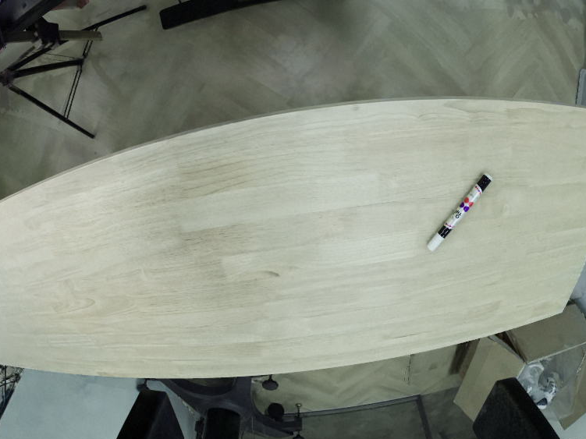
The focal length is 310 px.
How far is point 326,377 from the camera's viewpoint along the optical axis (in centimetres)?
176.1

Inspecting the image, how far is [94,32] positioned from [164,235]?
0.371 m

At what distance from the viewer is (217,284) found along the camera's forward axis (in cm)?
47.9

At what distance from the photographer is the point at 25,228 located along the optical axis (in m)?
0.416

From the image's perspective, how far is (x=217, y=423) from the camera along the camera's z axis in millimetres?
1378

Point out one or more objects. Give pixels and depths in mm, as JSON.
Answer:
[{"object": "black tripod stand", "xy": [12, 69], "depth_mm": 497}]

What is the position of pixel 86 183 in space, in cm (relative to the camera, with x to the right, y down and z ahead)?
(-30.5, -6.0, 38.6)

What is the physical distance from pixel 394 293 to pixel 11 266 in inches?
30.38

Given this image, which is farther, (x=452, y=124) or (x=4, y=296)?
(x=4, y=296)

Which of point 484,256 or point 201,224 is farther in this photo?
point 484,256

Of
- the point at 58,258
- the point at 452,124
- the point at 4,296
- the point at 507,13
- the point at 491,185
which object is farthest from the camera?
the point at 507,13

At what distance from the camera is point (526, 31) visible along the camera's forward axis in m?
0.814

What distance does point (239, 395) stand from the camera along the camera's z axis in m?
1.449

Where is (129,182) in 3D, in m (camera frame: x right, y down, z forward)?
(-0.228, -0.055, 0.390)

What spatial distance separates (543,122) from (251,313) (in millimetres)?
575

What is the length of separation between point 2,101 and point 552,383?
2.986 meters

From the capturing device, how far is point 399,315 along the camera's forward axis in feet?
1.720

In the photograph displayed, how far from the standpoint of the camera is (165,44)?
0.877 metres
